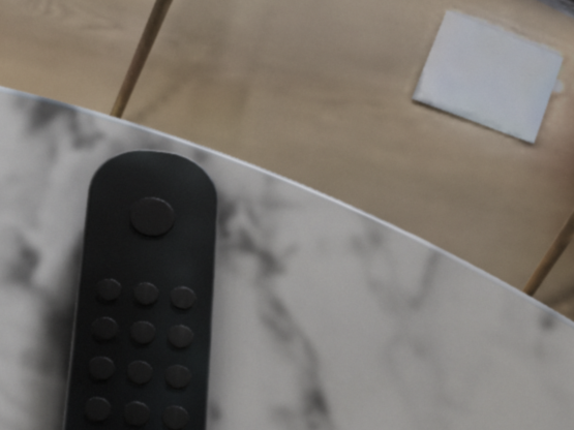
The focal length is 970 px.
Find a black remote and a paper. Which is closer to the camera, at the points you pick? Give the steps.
Black remote: at (156, 204), depth ≈ 26.4 cm
Paper: at (487, 58), depth ≈ 118.4 cm
Compare the depths: 26.4 < 118.4
Closer: black remote
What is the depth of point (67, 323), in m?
0.27
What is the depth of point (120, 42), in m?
1.15
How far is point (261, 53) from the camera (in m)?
1.16
